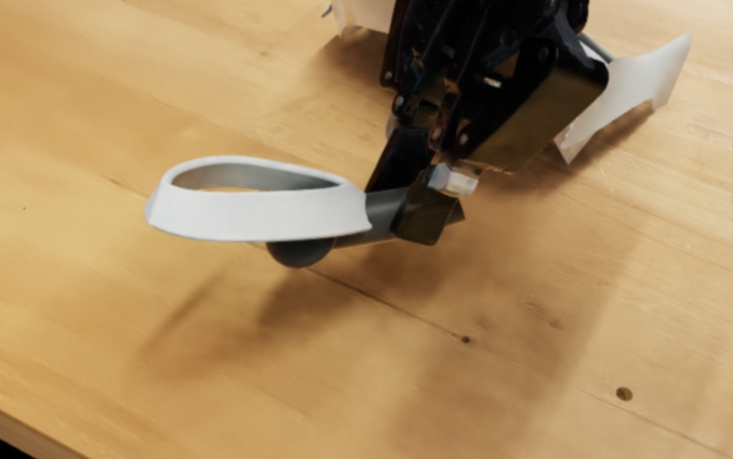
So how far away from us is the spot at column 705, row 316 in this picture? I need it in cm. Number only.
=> 48.8
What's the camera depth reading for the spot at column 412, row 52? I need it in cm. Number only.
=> 42.3
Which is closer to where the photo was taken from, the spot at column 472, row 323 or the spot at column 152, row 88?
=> spot at column 472, row 323
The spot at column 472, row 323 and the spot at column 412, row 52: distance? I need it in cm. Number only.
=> 13.8
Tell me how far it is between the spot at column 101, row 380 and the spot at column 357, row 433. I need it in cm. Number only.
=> 11.8
